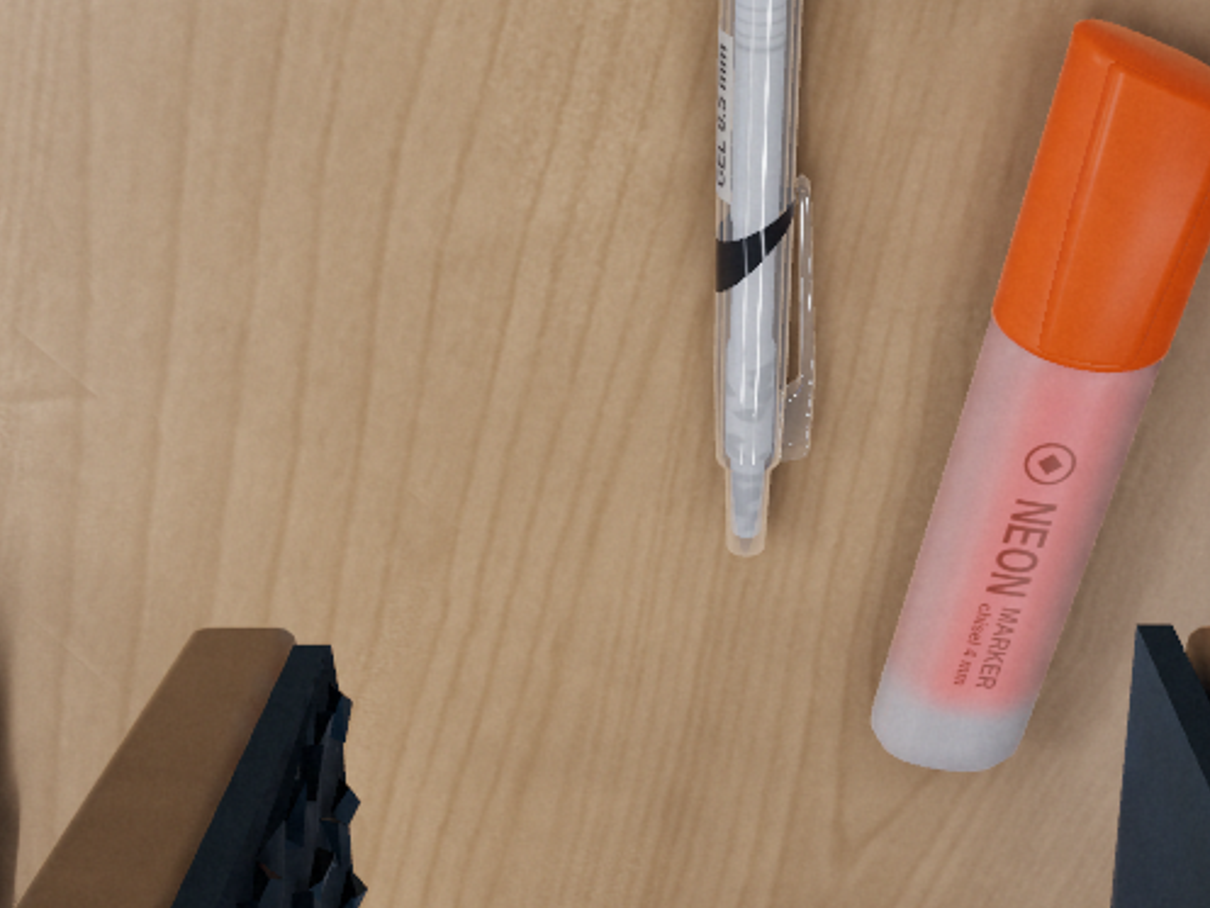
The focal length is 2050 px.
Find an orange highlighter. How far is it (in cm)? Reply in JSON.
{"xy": [1018, 485], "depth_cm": 28.3}
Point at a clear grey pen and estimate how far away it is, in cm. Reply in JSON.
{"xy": [748, 205], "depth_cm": 26.0}
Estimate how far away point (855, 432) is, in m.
0.29
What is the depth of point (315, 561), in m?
0.31
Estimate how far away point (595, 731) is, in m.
0.33
